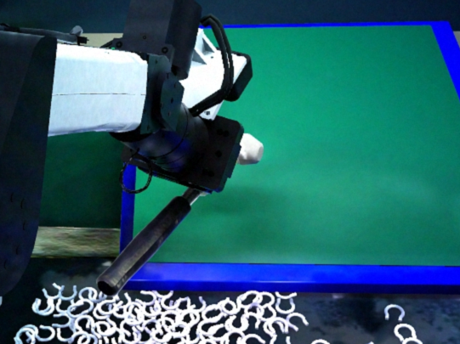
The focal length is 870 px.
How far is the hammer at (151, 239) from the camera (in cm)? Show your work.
Real size: about 2.3 cm
Opposite edges: (141, 230), (159, 247)
Size in the image = sqrt((159 - 141)^2 + (247 - 230)^2) = 25 px
Distance from the camera = focal length * real size / size in the image = 870 * 2.3 / 25 = 80.0 cm
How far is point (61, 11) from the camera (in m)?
1.347
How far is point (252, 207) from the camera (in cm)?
93.2
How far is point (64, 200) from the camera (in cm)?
99.2
